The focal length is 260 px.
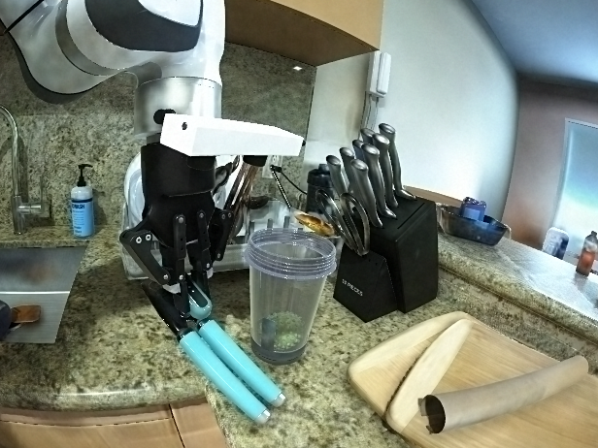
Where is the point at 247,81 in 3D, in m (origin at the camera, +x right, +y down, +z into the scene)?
(-0.165, -0.450, 0.745)

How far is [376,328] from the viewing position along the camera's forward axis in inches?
15.94

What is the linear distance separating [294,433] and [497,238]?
0.657 metres

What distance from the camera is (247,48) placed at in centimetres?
70.4

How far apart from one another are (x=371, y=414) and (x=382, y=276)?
213 mm

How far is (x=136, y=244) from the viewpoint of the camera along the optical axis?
19.4 centimetres

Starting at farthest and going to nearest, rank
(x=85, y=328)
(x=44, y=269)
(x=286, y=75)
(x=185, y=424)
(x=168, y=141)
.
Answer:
1. (x=286, y=75)
2. (x=44, y=269)
3. (x=185, y=424)
4. (x=85, y=328)
5. (x=168, y=141)

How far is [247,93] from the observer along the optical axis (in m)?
0.758

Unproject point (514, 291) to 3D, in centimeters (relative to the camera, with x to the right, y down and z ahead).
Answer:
(38.7, 12.3, 35.6)

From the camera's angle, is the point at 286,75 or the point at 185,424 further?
the point at 286,75

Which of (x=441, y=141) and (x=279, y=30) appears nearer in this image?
(x=279, y=30)

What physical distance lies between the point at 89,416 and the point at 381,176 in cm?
53.7

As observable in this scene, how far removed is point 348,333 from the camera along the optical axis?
15.23 inches

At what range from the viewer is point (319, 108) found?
93.3cm

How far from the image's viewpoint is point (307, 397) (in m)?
0.257

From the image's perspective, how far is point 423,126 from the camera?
1298mm

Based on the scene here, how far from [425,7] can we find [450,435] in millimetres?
1824
